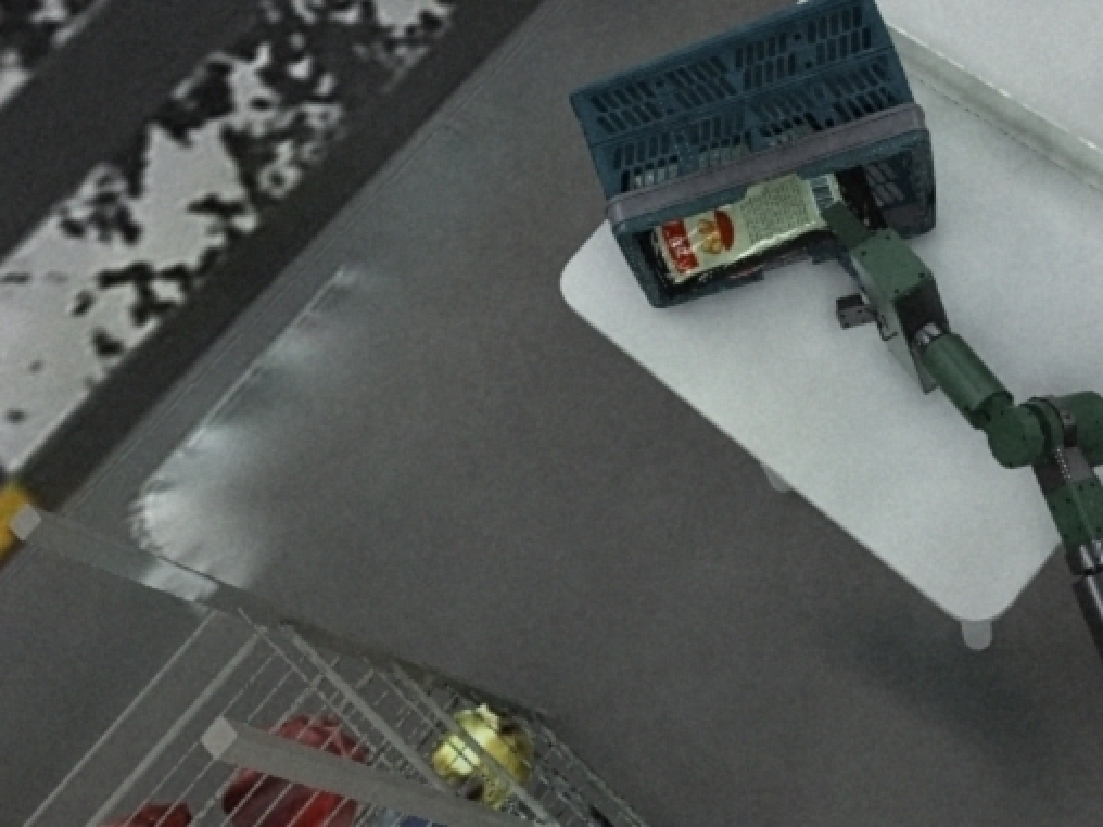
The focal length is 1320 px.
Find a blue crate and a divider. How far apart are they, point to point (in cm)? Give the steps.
Blue crate: at (797, 64), depth: about 120.4 cm
Divider: at (1019, 116), depth: about 133.0 cm
Gap in the image plane: about 23.7 cm
Depth gap = 133.0 - 120.4 = 12.6 cm
Total distance = sqrt(gap in the image plane^2 + depth gap^2) = sqrt(23.7^2 + 12.6^2) = 26.8 cm
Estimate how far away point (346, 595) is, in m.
2.194
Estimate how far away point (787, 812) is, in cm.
190.9
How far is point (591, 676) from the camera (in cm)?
204.8
